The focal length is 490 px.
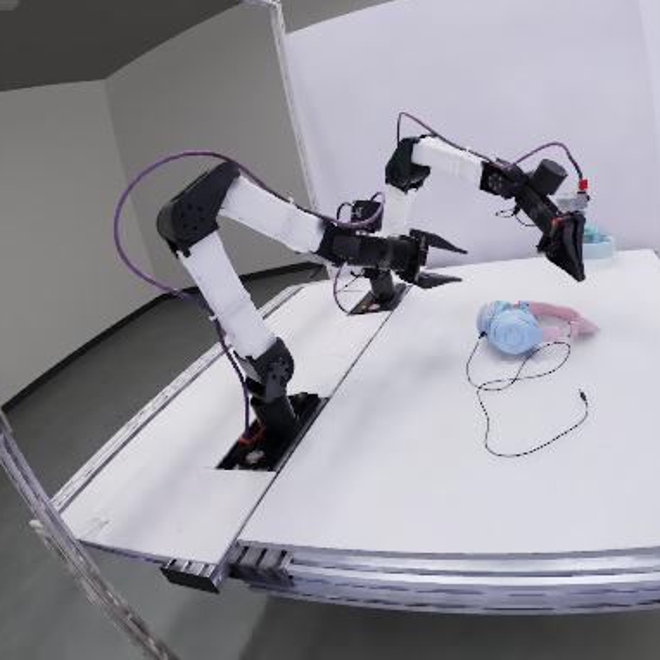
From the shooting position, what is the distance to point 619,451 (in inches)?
19.98

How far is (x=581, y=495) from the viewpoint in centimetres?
46.8

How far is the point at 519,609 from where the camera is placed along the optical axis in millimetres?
424

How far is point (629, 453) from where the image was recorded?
497 millimetres

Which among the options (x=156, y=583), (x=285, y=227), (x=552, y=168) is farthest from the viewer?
(x=156, y=583)

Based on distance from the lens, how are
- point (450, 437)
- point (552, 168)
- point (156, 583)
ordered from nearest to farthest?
1. point (450, 437)
2. point (552, 168)
3. point (156, 583)

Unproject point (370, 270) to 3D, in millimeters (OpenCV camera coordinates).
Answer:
(102, -153, 1253)

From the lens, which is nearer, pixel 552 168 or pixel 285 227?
pixel 285 227

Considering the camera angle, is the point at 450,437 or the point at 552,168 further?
the point at 552,168

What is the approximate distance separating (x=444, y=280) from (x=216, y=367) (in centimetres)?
62.9

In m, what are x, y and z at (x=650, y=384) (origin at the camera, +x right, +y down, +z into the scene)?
(0.473, 0.075, 0.609)

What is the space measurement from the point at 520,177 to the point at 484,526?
25.89 inches

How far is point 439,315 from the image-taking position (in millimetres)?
1103

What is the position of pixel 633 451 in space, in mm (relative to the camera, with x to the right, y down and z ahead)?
(366, 147, 498)

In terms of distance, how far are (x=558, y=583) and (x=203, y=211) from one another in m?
0.621

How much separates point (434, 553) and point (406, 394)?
1.179ft

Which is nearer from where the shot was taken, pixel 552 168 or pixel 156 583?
pixel 552 168

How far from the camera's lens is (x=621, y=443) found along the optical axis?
52.0cm

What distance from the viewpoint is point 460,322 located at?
1.031 meters

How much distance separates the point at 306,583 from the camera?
1.733 ft

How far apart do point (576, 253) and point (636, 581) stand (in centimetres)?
62.6

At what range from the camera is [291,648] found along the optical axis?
119.8 cm

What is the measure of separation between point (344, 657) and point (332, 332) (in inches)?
34.36
